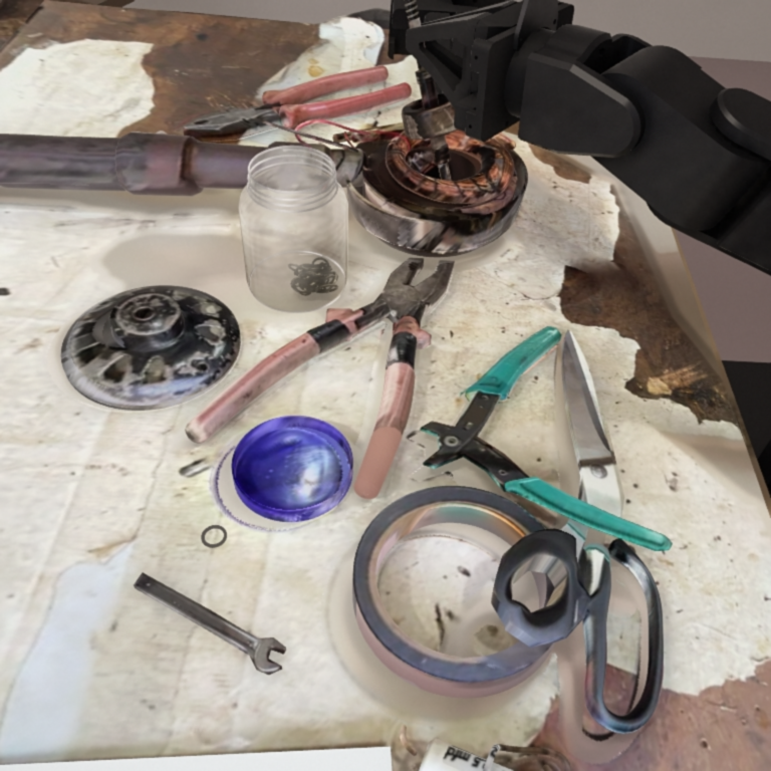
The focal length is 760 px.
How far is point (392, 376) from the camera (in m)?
0.514
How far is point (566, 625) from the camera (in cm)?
37.5
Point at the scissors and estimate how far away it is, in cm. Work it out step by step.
Pixel: (580, 577)
Edges: (519, 540), (662, 684)
Apparent size = √((662 - 519)² + (684 - 540)²) = 203 px
Actual size ≈ 10.0 cm
Depth = focal length · actual size / apparent size = 760 · 10.0 / 203 = 37.4 cm
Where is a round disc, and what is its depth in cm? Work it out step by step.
Pixel: (177, 351)
Edges: (61, 362), (239, 333)
Apparent size = √((239 - 61)² + (362 - 333)²) = 180 px
Actual size ≈ 12.2 cm
Depth = focal length · actual size / apparent size = 760 · 12.2 / 180 = 51.5 cm
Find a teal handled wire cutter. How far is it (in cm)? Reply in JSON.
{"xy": [498, 469], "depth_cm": 46.6}
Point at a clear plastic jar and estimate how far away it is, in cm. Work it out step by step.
Pixel: (309, 194)
Edges: (293, 145), (293, 312)
Apparent size = 312 - 145 = 167 px
Actual size ≈ 12.1 cm
Depth = focal length · actual size / apparent size = 760 · 12.1 / 167 = 55.1 cm
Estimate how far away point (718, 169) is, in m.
0.437
